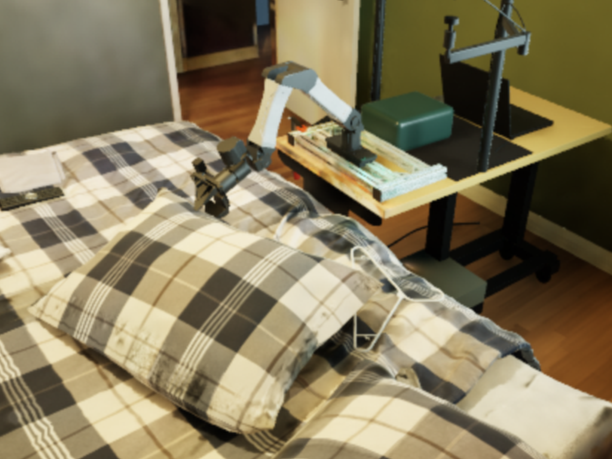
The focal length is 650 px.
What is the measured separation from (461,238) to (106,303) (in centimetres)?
197.4

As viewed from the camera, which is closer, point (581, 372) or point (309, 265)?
point (309, 265)

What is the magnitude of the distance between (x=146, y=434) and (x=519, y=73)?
2.320 metres

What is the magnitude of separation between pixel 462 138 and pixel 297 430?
1357mm

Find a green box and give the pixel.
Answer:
(383, 118)

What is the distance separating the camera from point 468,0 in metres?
3.015

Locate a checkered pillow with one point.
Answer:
(236, 340)

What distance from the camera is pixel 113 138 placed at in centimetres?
246.2

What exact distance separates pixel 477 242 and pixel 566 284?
0.427 m

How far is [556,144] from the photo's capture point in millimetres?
2280

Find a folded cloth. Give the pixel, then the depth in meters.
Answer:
(23, 177), 2.203 meters

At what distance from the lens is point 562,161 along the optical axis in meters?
2.867

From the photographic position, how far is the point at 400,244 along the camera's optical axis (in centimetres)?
304.4

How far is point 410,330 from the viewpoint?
1576mm

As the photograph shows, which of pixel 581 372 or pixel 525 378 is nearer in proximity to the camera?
pixel 525 378

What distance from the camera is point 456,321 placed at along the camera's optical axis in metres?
1.598

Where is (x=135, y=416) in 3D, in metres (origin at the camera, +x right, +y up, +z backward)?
(-0.343, -0.380, -1.380)

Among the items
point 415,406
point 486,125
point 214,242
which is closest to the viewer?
point 415,406

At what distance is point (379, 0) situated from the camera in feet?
7.386

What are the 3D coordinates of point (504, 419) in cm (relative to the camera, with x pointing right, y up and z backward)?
(42.4, -40.6, -137.4)
